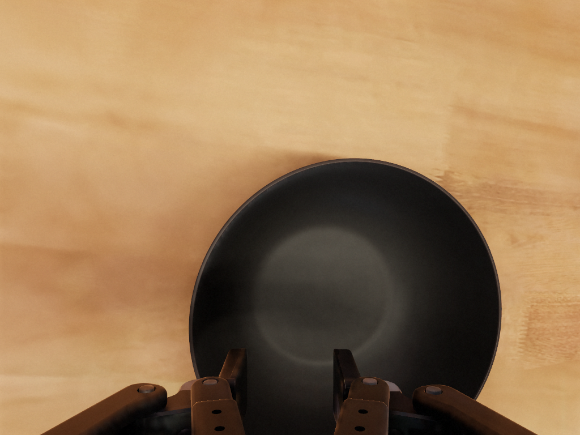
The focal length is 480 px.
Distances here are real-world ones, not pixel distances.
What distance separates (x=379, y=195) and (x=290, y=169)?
0.058m

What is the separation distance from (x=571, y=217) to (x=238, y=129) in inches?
9.72

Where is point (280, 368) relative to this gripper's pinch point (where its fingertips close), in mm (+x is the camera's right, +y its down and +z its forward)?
(-6, 32, 110)

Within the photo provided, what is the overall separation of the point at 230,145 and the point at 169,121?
0.039 meters

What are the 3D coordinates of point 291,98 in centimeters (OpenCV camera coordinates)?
(0.1, -7.5, 30.4)

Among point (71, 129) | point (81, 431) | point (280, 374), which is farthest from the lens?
point (280, 374)

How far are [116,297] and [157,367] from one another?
0.165 ft

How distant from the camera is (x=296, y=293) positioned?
12.18 inches

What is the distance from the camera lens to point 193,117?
293 mm

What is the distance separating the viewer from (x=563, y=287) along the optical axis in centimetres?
35.2

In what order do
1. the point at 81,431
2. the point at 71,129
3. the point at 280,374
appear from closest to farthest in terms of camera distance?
1. the point at 81,431
2. the point at 71,129
3. the point at 280,374

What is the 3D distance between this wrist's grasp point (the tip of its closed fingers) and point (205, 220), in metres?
0.130

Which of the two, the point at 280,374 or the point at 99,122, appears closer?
the point at 99,122

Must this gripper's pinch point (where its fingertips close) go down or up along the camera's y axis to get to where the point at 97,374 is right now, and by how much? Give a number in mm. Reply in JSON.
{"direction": "down", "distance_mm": 31}

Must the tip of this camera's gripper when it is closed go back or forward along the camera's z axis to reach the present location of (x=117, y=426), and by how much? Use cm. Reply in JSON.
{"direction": "back", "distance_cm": 6.9}

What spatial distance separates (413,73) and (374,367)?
0.639 ft

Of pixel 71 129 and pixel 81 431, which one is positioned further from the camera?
pixel 71 129

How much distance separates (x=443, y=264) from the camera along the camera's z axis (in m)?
0.300

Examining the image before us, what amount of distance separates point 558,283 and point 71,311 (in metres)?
0.331

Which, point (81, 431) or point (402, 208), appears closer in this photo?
point (81, 431)

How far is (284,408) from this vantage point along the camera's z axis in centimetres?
29.2

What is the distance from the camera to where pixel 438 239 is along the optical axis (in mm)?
294

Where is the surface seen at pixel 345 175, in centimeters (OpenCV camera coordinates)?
(3.2, -2.4, 27.5)

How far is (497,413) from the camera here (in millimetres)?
130

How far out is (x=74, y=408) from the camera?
0.291m

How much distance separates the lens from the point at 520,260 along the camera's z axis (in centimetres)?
34.3

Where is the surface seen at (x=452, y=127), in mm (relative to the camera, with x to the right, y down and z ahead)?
(110, -61, 326)
